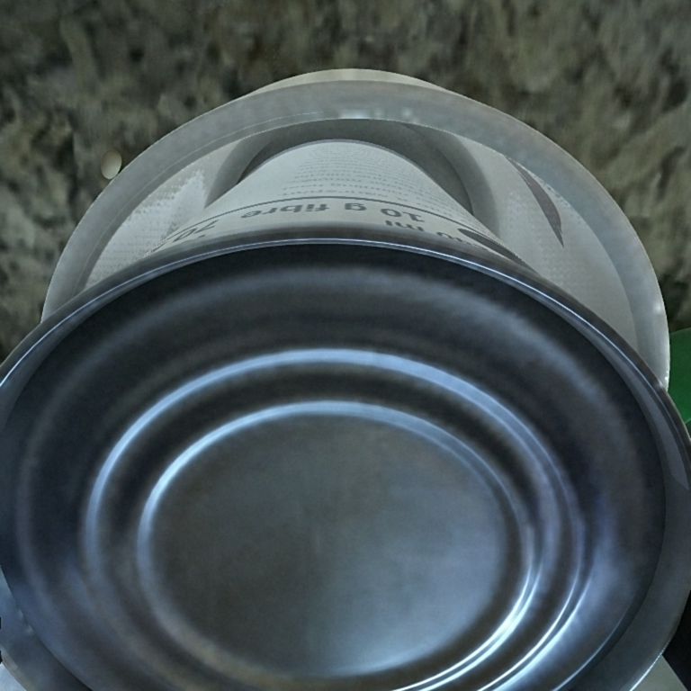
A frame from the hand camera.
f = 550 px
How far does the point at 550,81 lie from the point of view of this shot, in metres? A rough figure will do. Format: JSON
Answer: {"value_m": 0.16}
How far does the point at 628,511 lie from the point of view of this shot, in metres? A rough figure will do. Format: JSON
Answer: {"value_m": 0.06}
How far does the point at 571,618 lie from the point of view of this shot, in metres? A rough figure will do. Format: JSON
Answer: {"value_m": 0.06}
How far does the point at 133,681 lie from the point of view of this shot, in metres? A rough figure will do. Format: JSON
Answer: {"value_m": 0.07}
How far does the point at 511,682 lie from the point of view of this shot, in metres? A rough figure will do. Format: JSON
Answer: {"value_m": 0.07}
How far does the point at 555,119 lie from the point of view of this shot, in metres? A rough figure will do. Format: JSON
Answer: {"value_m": 0.16}
